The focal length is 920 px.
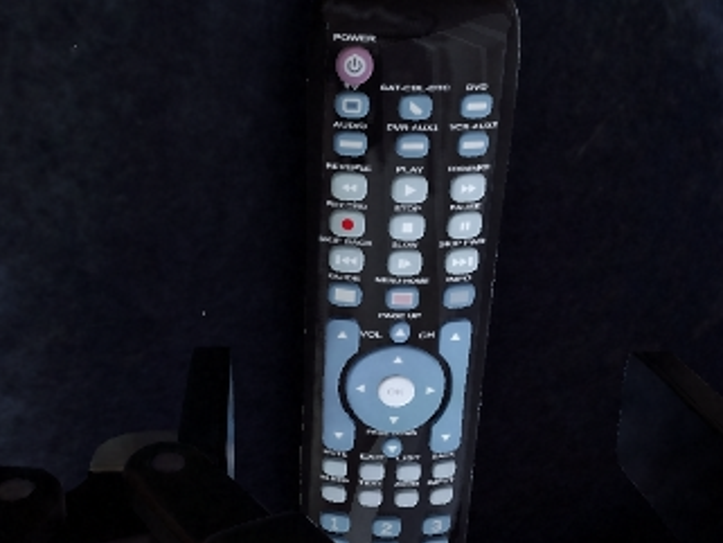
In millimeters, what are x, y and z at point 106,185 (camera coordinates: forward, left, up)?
(214, 61, 20)

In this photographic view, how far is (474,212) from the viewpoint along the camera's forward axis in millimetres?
225

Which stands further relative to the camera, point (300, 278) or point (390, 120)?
point (300, 278)

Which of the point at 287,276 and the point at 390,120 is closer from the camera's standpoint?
the point at 390,120

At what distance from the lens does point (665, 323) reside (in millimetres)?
309

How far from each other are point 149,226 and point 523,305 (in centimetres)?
11.7

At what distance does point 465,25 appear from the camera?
208 mm

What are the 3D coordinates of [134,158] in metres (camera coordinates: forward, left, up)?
(0.214, 0.054, 0.027)

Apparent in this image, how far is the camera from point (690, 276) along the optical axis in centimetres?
30.8

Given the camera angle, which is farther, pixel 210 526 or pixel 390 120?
pixel 390 120

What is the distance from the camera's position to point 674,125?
0.932 feet

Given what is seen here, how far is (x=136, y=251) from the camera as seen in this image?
222 mm

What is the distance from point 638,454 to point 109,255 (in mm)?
126

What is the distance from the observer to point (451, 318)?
0.237 metres

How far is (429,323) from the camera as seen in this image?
9.29 inches

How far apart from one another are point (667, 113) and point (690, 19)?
1.15 inches

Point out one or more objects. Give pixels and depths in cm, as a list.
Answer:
- black remote (431, 217): 22.4 cm
